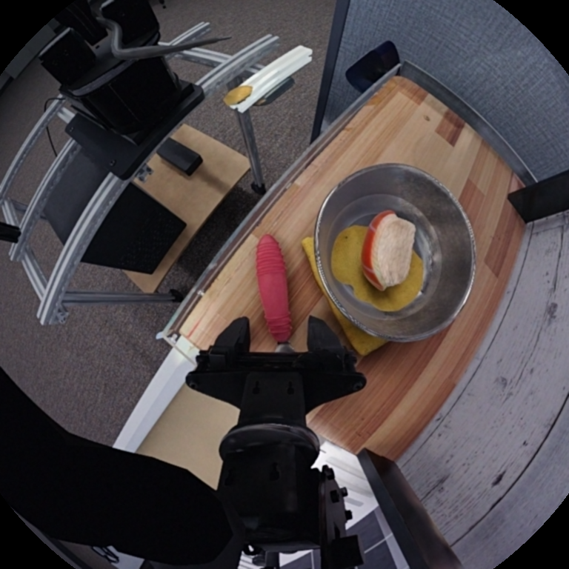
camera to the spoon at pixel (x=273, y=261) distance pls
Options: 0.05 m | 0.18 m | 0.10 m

0.18 m

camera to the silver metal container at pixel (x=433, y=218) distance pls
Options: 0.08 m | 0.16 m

0.16 m

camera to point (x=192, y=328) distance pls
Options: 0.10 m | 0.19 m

0.19 m

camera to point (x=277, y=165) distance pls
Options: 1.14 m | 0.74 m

0.74 m

